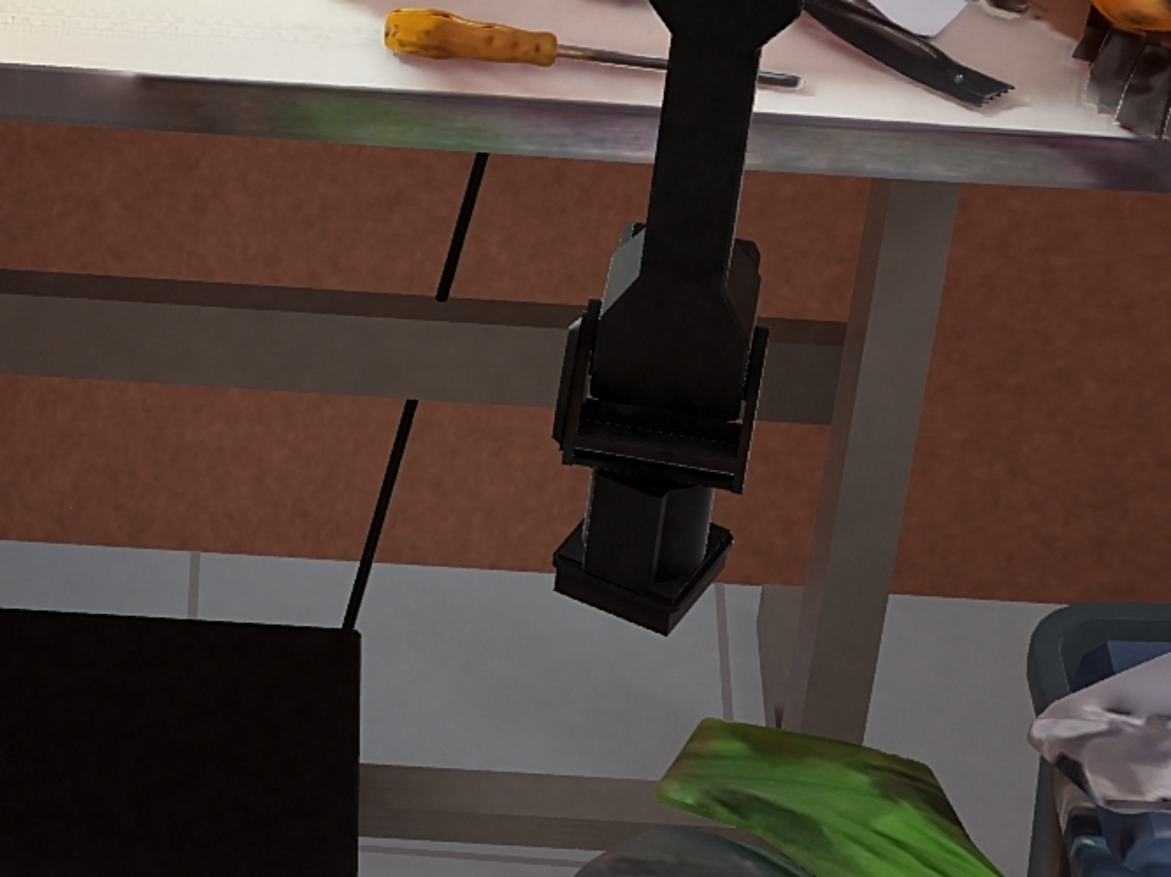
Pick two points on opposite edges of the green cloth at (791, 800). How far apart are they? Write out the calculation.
True size ≈ 17.7 cm
Endpoints: (663, 775), (968, 836)
Size in the image = √((968 − 663)² + (836 − 775)²) = 311 px
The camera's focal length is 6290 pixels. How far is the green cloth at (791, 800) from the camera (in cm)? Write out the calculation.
Distance = focal length × true size / size in the image = 6290 × 17.7 / 311 = 358.0 cm
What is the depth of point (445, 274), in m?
3.763
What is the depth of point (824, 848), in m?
3.493
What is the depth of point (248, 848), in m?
3.780
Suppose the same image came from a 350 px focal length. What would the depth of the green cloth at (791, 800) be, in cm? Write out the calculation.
Distance = focal length × true size / size in the image = 350 × 17.7 / 311 = 19.9 cm
